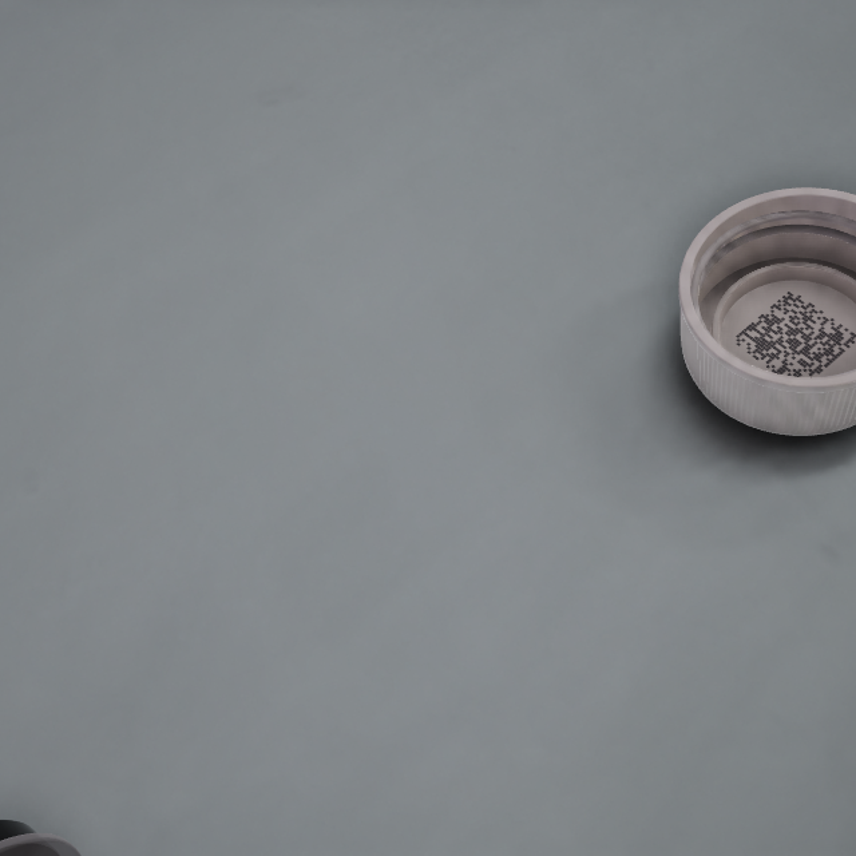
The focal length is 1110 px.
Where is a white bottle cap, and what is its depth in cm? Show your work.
Pixel: (773, 343)
Edge pixels: (809, 187), (809, 435)
Size in the image = 435 - 187 = 248 px
True size ≈ 3.2 cm
Distance from the camera = focal length * true size / size in the image = 1110 * 3.2 / 248 = 14.3 cm
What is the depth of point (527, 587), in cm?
14.0
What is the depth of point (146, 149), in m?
0.19
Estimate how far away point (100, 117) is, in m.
0.20
